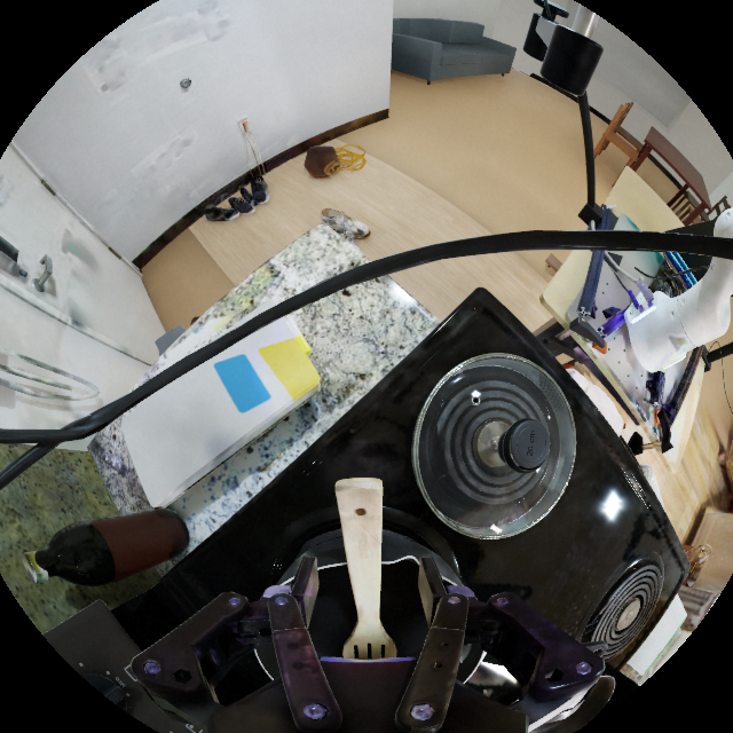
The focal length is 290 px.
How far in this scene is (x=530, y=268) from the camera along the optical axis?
142.7 centimetres

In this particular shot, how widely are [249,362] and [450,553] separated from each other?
32.3 centimetres

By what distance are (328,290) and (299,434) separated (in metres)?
0.308

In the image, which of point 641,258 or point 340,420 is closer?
point 340,420

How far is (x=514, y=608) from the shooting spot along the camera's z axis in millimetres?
71

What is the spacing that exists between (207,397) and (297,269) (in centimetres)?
24.0

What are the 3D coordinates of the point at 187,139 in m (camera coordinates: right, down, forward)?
(-1.009, -1.280, 1.052)

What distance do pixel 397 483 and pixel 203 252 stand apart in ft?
5.797

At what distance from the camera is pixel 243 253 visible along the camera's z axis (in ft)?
4.792

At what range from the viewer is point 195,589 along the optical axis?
0.814ft

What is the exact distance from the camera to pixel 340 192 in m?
1.578

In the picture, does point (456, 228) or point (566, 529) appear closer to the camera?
point (566, 529)

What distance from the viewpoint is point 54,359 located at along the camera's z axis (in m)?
0.393

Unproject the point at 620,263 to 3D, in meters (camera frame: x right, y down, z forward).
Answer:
(0.678, -0.274, 0.531)

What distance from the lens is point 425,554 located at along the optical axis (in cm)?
22.2

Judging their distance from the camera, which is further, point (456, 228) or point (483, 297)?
point (456, 228)

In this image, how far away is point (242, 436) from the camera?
0.984 ft

